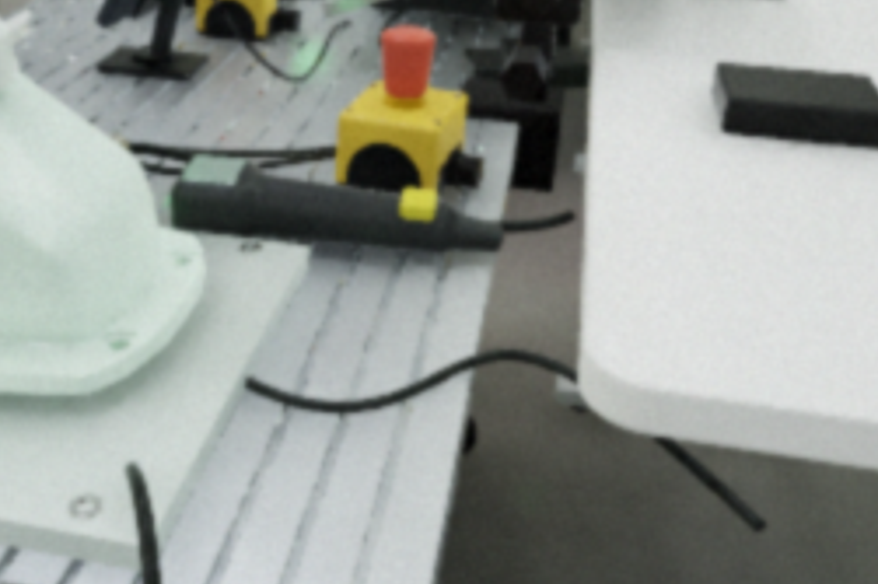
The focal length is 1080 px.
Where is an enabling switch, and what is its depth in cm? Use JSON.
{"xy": [390, 215], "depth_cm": 60.6}
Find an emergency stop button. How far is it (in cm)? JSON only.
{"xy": [411, 152], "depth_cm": 66.6}
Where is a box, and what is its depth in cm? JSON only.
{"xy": [844, 124], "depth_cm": 66.2}
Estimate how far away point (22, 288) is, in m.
0.454
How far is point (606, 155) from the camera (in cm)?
64.8
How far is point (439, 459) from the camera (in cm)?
45.6
